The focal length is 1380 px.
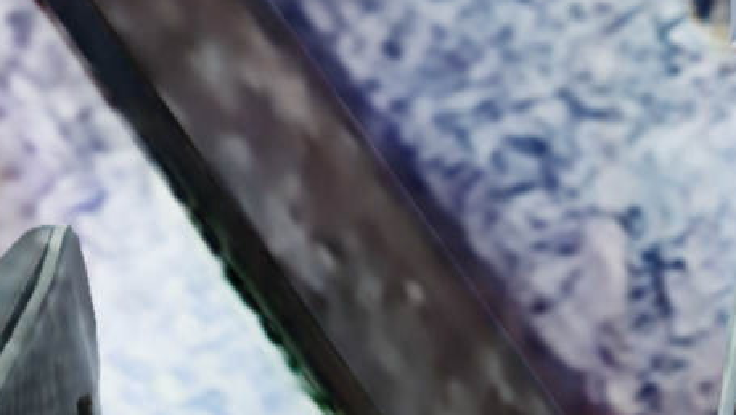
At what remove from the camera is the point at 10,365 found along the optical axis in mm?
80

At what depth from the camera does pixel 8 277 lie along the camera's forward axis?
0.298ft

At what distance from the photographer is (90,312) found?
104mm

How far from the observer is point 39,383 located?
0.085m

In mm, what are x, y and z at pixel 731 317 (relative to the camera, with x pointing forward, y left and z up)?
(104, -27, -8)

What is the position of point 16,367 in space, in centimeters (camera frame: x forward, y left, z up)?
(8.0, 2.0, -0.9)

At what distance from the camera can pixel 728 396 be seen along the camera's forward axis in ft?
0.319

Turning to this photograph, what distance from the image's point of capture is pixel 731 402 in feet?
0.315

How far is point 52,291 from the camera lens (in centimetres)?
8.9

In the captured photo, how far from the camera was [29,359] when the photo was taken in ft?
0.271

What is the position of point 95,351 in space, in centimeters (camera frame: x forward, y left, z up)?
(10.6, 2.1, -1.1)

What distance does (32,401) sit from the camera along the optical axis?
0.275 ft
